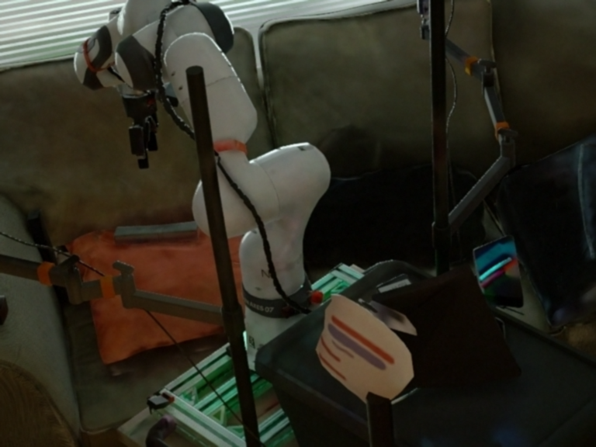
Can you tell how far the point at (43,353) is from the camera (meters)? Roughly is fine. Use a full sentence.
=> The distance between the lens and the point at (43,353) is 3.1 m.
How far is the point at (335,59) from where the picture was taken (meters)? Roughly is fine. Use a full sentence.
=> The camera is separated from the point at (335,59) by 3.5 m.
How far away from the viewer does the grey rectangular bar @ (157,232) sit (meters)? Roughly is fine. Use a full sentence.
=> The grey rectangular bar @ (157,232) appears at a camera distance of 3.4 m.
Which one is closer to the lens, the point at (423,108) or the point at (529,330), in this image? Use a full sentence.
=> Between the point at (423,108) and the point at (529,330), the one closer to the camera is the point at (529,330).
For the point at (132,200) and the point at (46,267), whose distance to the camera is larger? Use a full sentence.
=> Out of the point at (132,200) and the point at (46,267), the one further from the camera is the point at (132,200).
